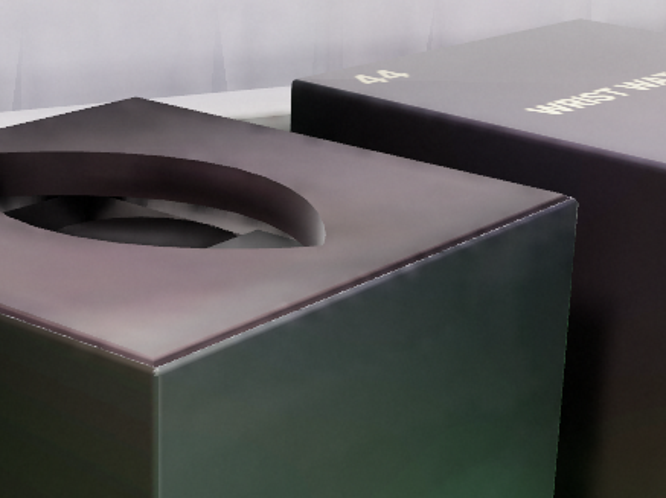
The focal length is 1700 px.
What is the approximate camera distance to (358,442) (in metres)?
0.222

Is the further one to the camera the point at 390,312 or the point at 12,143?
the point at 12,143

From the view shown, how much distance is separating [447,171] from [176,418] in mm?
89

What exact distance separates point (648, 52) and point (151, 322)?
0.184 m

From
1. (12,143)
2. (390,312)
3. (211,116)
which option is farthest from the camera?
(211,116)

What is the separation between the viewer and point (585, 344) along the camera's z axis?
0.288 meters

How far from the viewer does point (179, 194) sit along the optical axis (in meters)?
0.270

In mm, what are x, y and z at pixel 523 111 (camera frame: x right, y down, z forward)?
(34, -24, 301)

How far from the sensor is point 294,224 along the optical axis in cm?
25.4

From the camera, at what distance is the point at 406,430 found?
9.10 inches

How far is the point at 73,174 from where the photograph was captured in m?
0.271

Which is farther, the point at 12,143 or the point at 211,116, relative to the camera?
the point at 211,116

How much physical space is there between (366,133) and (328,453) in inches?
4.11

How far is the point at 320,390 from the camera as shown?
213mm

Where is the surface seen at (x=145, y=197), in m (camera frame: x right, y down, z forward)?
(-0.030, -0.008, 0.272)

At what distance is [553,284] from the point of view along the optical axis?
0.840ft

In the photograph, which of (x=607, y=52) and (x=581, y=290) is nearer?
(x=581, y=290)

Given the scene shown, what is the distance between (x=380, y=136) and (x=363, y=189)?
55 mm

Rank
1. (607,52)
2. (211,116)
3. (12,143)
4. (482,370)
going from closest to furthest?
(482,370)
(12,143)
(211,116)
(607,52)

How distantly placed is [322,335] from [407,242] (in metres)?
0.026

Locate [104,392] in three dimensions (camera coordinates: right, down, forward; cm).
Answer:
(-2.6, 1.6, 19.2)

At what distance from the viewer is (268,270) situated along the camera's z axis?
218mm

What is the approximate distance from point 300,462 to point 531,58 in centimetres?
15.4
